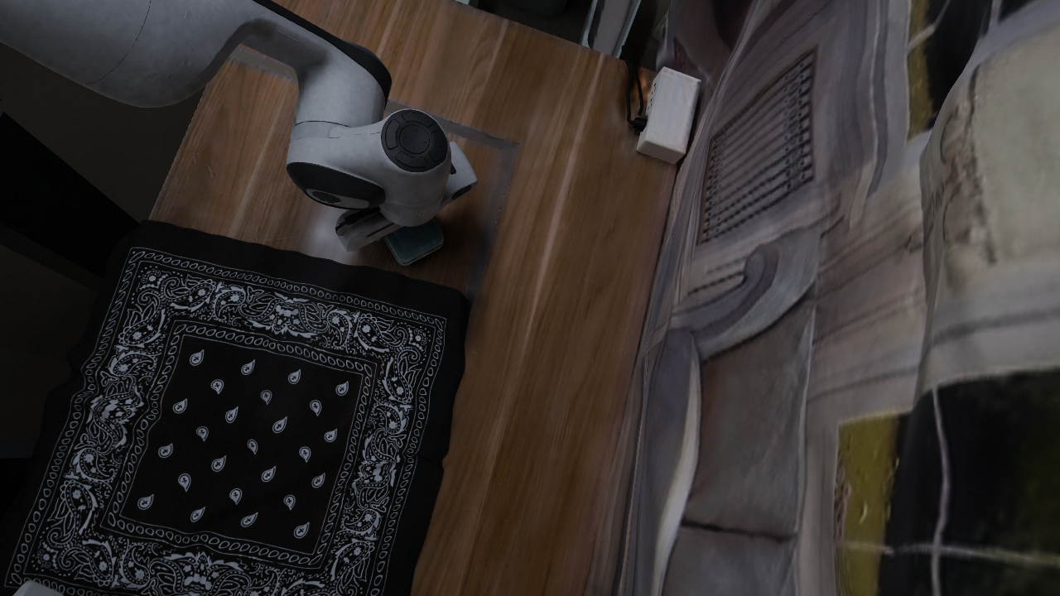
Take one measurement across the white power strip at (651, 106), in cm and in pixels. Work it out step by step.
Actual size ≈ 14.2 cm
Endpoints: (641, 153), (660, 70)
Apparent size = √((660 - 641)² + (153 - 70)²) = 85 px
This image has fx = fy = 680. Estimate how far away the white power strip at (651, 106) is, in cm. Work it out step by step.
Depth = focal length × actual size / apparent size = 680 × 14.2 / 85 = 113.6 cm
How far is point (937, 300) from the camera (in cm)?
35.7
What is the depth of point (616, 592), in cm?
79.4
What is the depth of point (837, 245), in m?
0.534
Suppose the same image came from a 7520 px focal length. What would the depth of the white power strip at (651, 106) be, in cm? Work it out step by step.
Depth = focal length × actual size / apparent size = 7520 × 14.2 / 85 = 1256.3 cm
